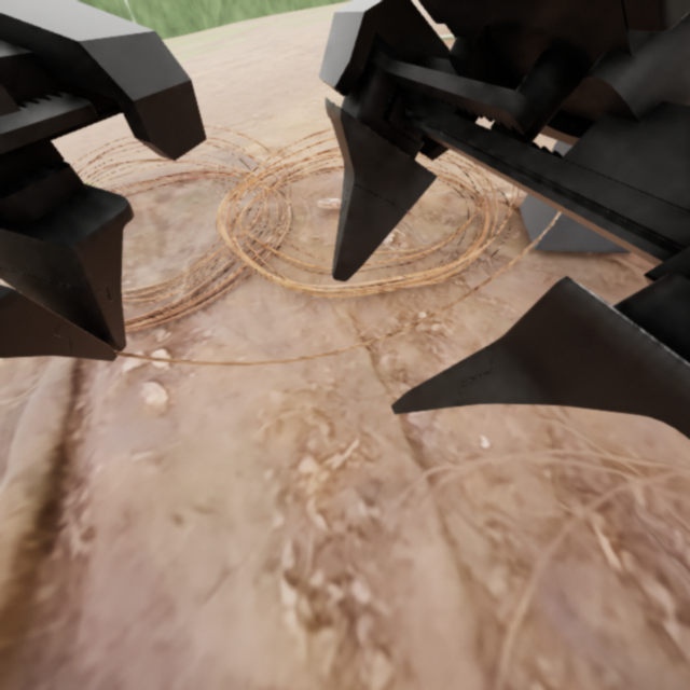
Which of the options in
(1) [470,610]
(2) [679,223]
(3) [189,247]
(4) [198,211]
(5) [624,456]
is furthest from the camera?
(4) [198,211]

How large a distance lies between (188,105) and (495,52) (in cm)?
11.0

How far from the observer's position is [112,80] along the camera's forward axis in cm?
6.5

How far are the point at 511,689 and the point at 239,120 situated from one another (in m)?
1.676

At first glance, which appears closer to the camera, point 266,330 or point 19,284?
point 19,284

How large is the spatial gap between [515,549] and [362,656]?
146mm

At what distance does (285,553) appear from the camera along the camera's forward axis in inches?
7.73

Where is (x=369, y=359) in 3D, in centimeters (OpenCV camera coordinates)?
(3.4, 2.0, 29.9)

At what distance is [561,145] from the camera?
35.2 centimetres

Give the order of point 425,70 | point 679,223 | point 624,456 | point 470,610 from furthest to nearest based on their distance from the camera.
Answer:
point 624,456 > point 470,610 > point 425,70 > point 679,223

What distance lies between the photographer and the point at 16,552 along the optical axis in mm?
201

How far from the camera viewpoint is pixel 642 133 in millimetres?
39

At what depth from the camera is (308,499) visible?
21.2 centimetres

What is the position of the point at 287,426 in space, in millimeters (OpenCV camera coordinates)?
(-66, 94, 247)

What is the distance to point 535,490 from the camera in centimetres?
20.9

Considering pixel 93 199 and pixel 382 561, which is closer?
pixel 93 199

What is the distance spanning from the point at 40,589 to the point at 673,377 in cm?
43.4

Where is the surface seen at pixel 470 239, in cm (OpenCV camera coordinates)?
(25.3, -21.2, 43.3)

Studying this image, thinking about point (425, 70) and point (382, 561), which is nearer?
point (425, 70)

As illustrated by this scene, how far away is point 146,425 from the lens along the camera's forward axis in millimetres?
259

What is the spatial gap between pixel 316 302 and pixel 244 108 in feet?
4.811

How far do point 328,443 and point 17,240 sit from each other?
23.8 cm

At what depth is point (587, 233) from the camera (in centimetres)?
34.8
